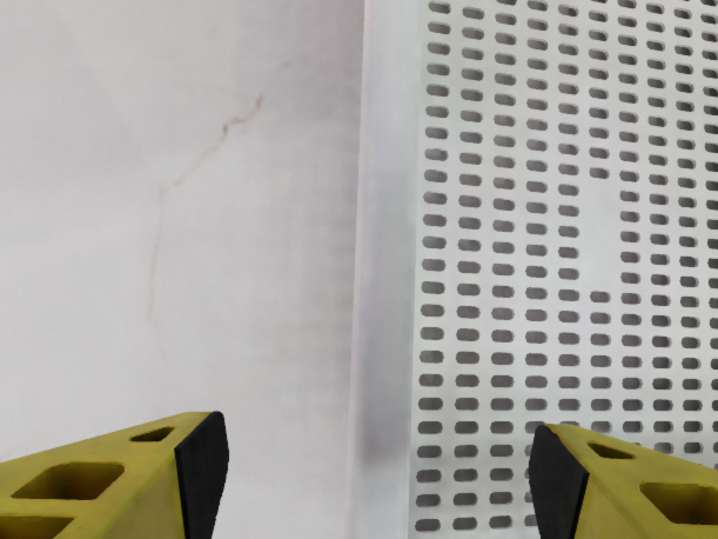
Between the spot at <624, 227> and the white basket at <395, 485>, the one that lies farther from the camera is the spot at <624, 227>.
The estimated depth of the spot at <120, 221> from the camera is 203mm.
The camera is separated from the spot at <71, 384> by 194mm.
